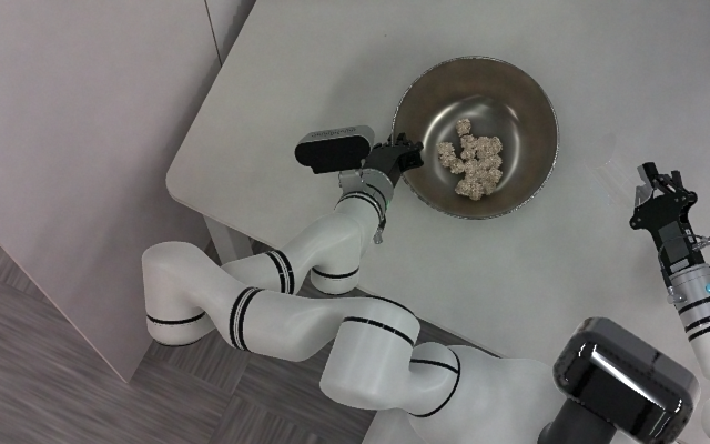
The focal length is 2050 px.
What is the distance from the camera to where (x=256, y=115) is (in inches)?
109.50

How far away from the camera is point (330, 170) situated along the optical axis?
248.2 cm

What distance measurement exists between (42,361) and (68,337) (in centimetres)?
5.8

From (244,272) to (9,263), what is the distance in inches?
50.22

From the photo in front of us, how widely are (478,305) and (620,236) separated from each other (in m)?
0.213

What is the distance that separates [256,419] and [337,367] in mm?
1329

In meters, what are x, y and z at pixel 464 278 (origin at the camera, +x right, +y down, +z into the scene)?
(0.146, 0.075, 2.732)

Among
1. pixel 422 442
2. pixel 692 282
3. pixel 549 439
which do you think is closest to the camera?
pixel 549 439

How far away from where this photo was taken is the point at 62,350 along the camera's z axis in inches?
136.41

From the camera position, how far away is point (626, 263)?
8.970ft

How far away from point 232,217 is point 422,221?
0.255 metres

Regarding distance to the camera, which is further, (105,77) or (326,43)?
(326,43)

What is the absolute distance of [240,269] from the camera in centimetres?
231.1

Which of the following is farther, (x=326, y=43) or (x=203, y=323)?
(x=326, y=43)

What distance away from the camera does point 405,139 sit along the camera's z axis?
8.758 ft

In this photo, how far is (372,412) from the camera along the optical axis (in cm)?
343.8

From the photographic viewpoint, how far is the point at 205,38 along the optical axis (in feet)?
8.878

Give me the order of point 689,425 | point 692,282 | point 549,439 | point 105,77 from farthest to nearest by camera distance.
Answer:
point 689,425, point 692,282, point 105,77, point 549,439

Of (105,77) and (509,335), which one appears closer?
(105,77)

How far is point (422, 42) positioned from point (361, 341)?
770mm

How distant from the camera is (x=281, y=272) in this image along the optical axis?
2.327m

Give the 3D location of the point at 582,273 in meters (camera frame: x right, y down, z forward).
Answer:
(0.304, 0.069, 2.732)

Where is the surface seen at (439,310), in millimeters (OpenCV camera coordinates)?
(113, 117, 2723)
